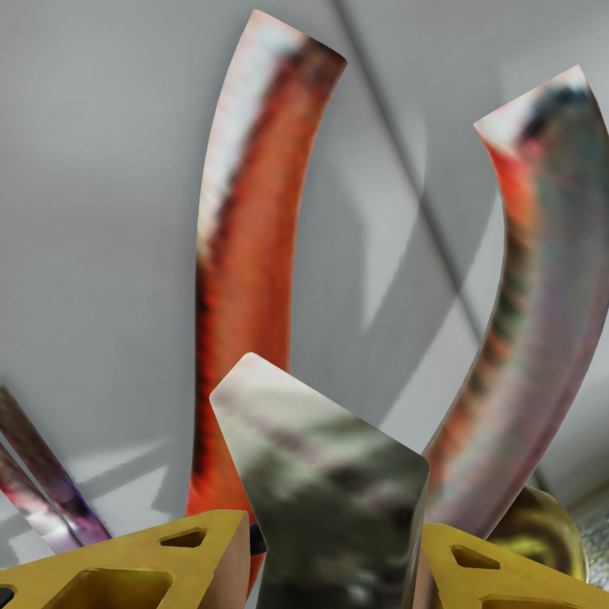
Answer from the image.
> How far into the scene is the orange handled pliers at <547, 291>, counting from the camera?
11.5 centimeters
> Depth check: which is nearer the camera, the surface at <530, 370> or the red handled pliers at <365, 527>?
The red handled pliers at <365, 527>
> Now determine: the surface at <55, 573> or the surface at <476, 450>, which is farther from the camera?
The surface at <476, 450>
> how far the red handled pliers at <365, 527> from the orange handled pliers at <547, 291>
6.6 centimeters
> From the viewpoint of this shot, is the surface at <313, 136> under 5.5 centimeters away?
No
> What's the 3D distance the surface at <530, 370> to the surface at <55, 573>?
8.4 centimeters
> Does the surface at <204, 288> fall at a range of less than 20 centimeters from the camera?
Yes
